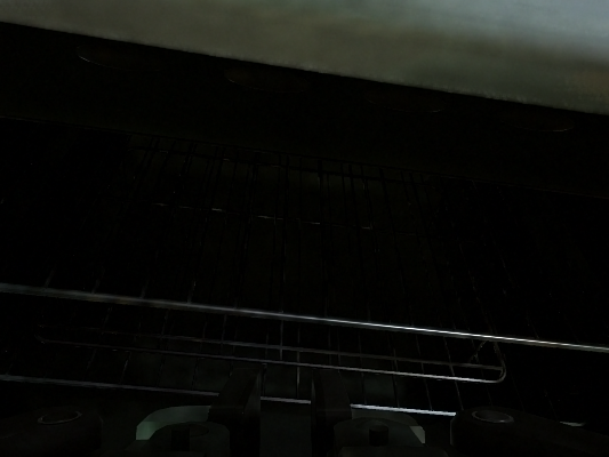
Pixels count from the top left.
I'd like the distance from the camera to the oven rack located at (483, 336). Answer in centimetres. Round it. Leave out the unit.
29
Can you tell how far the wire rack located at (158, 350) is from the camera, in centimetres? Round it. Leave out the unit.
31
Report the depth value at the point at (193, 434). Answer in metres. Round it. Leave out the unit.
0.07
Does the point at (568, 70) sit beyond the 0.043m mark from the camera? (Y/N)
Y
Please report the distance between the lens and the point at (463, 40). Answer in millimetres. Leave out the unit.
90
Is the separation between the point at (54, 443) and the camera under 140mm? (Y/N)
Y
